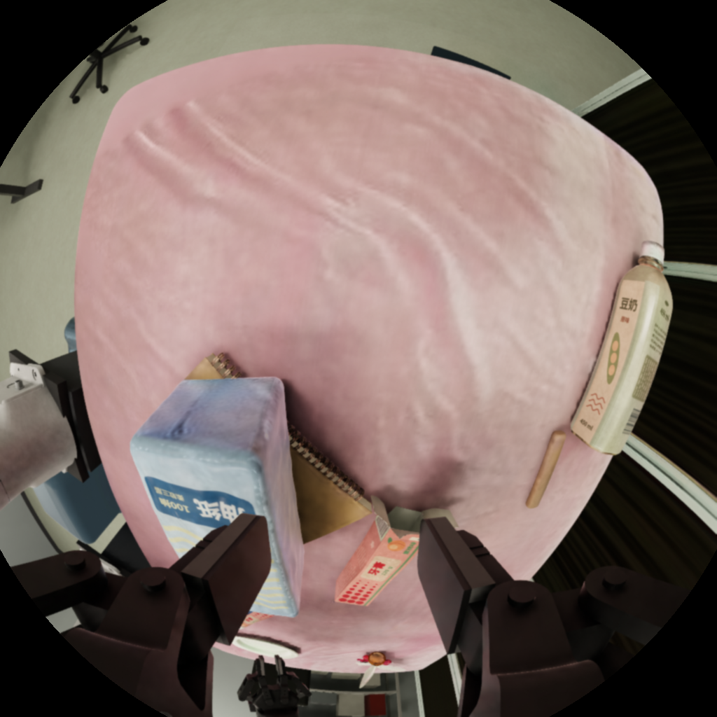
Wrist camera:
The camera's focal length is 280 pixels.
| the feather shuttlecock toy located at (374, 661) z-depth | 38 cm. |
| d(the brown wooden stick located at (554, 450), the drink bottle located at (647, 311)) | 17 cm. |
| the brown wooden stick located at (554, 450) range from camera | 23 cm. |
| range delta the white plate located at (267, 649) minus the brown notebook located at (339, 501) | 19 cm. |
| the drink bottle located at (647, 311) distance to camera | 15 cm. |
